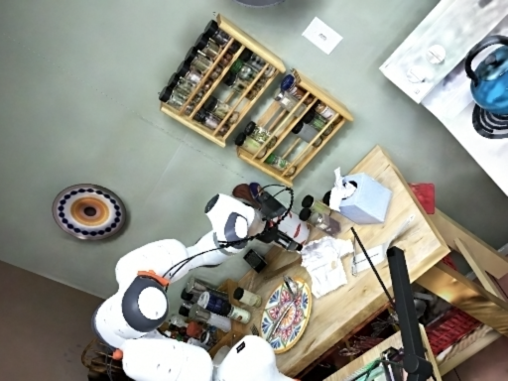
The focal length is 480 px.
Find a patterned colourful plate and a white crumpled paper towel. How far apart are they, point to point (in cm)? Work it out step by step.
Patterned colourful plate: at (297, 320), depth ~ 160.0 cm
White crumpled paper towel: at (320, 276), depth ~ 159.8 cm
Difference in the image plane ~ 16.9 cm
Depth difference = 160.0 - 159.8 = 0.2 cm
Distance = sqrt(difference in the image plane**2 + depth difference**2) = sqrt(16.9**2 + 0.2**2) = 16.9 cm
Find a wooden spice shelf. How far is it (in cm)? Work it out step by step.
Pixel: (307, 85)
Opposite edges: (266, 172), (324, 90)
Size in the image = sqrt((324 - 266)**2 + (172 - 90)**2) = 100 px
Actual size ~ 32.9 cm
Depth = focal length * actual size / size in the image = 480 * 32.9 / 100 = 157.9 cm
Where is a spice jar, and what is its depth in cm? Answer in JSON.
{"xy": [317, 121], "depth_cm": 155.6}
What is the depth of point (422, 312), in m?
1.47
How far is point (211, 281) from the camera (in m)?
2.04
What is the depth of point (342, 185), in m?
1.53
